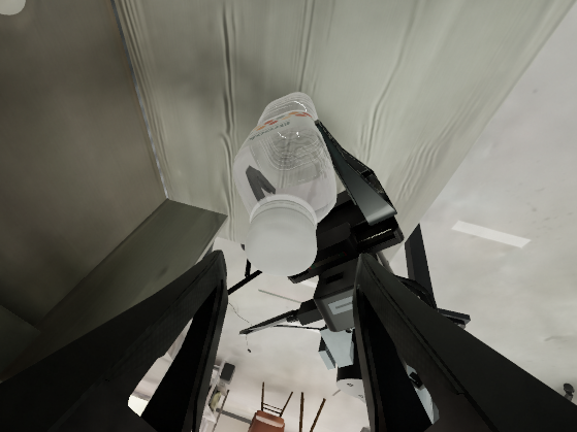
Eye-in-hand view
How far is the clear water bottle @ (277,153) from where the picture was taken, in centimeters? 13 cm
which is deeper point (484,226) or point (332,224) point (484,226)
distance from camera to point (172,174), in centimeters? 45 cm
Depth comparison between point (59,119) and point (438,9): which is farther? point (59,119)
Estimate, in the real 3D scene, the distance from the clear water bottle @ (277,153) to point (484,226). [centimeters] 138 cm
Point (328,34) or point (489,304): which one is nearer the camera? point (328,34)
